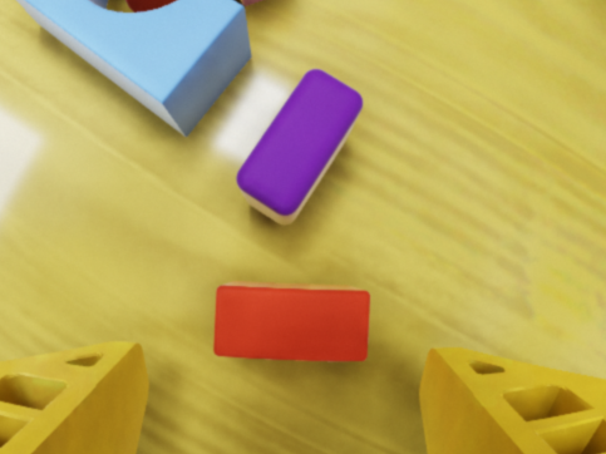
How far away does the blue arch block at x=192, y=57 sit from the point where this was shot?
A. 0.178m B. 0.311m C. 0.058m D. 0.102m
D

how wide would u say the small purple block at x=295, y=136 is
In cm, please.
1.5cm

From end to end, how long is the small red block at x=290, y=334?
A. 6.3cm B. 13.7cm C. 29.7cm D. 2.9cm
D

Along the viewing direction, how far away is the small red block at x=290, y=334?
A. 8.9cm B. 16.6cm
A

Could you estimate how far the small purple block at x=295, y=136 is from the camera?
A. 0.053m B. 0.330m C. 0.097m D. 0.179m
C

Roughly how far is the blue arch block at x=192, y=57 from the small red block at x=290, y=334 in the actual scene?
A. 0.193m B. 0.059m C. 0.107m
B

